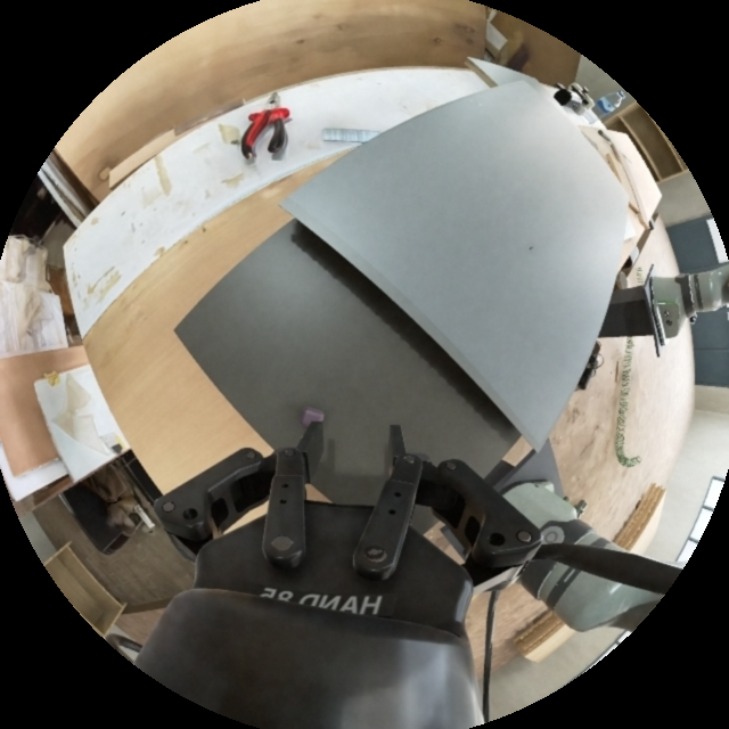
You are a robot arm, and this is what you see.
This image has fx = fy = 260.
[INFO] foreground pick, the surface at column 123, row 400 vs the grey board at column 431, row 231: The grey board at column 431, row 231.
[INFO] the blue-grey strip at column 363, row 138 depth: 27.3cm.
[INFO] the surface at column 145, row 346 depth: 24.2cm.
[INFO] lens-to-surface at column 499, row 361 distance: 20.2cm.
